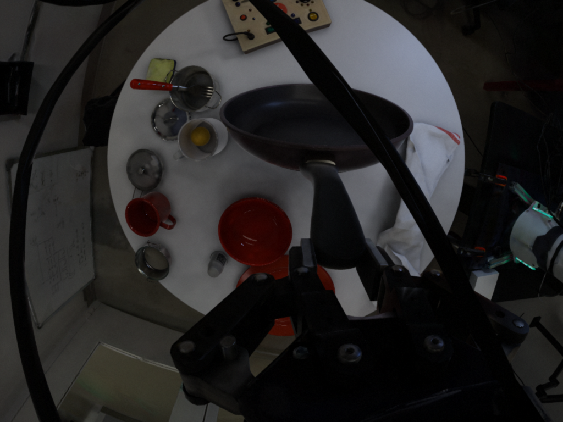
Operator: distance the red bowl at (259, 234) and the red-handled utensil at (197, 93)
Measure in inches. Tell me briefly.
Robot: Close to 13.8 inches.
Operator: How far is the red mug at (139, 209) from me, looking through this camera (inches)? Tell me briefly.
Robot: Maybe 24.5 inches.
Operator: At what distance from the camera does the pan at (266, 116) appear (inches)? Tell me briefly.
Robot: Depth: 20.8 inches.
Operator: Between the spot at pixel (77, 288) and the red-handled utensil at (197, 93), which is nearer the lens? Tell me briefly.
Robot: That would be the red-handled utensil at (197, 93).
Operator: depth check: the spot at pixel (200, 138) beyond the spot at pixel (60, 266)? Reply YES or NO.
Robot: NO
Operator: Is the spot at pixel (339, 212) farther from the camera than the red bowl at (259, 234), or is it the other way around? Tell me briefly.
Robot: I'd go with the red bowl at (259, 234).
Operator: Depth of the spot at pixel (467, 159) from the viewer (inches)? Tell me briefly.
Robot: The camera is 51.6 inches from the spot at pixel (467, 159).
